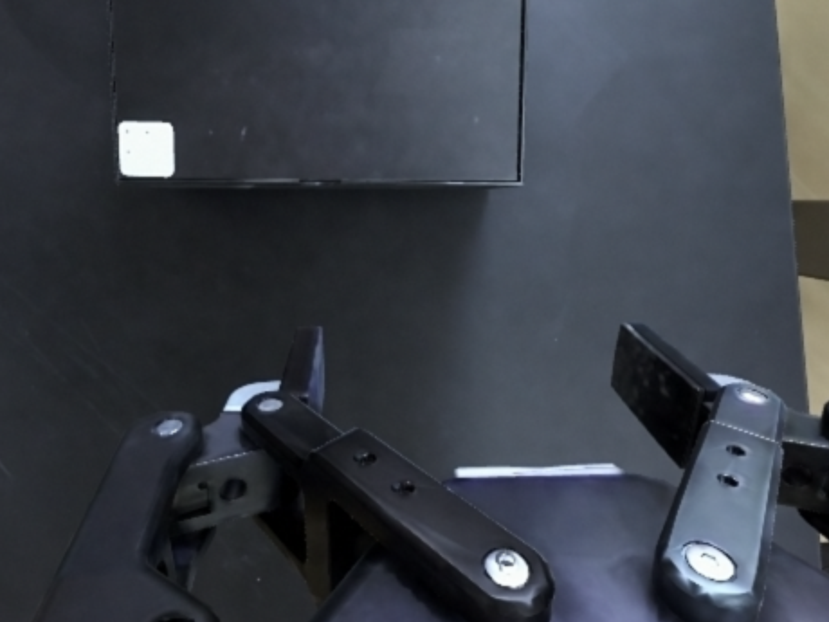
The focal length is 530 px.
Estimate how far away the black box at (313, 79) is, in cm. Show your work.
Actual size ≈ 19.3 cm
Endpoints: (115, 78), (520, 82)
Size in pixels = √((520 − 115)² + (82 − 78)²) = 405 px
Depth = focal length × actual size / size in pixels = 530 × 19.3 / 405 = 25.3 cm
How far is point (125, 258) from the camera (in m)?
0.338
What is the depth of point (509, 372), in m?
0.353
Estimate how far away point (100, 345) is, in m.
0.343
